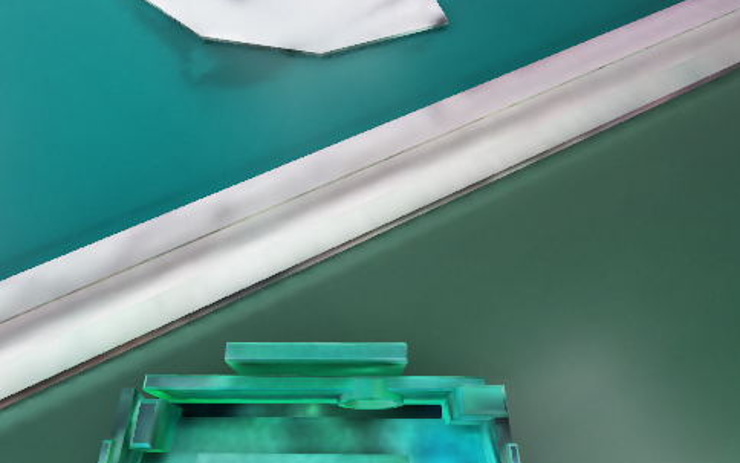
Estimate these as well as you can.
Input: Can you see whether the surface at 659,309 or the surface at 396,442 is farther from the camera?
a: the surface at 396,442
b: the surface at 659,309
Output: b
Input: Quick one: the surface at 557,265 nearer the lens than the surface at 485,42?
a: Yes
b: No
Output: a
Input: The surface at 434,225: less than 7 cm from camera?
a: No
b: Yes
Output: a
